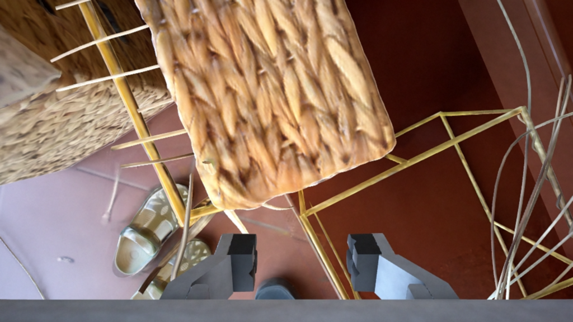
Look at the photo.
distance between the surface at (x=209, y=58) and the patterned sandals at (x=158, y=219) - 48.3 cm
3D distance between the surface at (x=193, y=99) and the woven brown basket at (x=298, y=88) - 7.6 cm
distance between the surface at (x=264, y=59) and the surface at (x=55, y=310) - 18.0 cm
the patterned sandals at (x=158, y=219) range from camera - 60.0 cm
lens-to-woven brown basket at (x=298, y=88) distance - 20.8 cm
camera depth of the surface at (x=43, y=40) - 29.0 cm
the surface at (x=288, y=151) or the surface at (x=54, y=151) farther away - The surface at (x=54, y=151)
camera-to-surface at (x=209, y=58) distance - 21.1 cm
